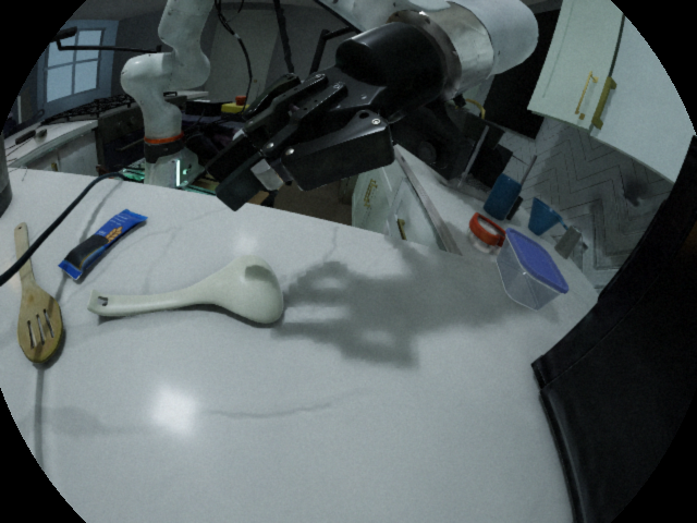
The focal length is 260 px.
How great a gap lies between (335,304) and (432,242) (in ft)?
1.279

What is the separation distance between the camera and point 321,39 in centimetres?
54.5

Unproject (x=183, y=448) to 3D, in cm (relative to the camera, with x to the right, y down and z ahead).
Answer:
(-10.8, 12.3, 11.1)

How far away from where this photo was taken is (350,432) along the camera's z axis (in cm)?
15.8

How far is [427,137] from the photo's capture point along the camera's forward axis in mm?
204

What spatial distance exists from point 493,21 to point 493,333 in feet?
1.108

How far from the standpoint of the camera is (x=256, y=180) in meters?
0.146

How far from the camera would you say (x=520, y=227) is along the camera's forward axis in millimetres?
705

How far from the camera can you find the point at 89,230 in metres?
0.211

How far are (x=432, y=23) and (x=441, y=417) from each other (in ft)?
0.997

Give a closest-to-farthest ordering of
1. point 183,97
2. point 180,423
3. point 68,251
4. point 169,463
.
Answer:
point 169,463 < point 180,423 < point 68,251 < point 183,97

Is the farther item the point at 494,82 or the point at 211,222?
the point at 494,82

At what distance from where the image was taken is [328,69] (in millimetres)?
158

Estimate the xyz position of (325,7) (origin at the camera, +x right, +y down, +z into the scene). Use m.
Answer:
(-0.034, -0.369, 0.238)

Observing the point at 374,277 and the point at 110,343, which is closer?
the point at 110,343

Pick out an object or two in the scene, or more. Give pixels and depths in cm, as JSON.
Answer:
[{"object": "blue lid", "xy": [530, 255], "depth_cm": 36.2}, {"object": "cream cooking utensil", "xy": [243, 283], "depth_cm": 20.1}, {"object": "blue black packet", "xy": [72, 259], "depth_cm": 16.0}, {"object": "blue lidded container", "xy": [511, 274], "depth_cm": 35.5}]

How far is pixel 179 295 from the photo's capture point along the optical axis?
19.2cm

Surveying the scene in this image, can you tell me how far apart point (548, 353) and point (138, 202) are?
0.576 m
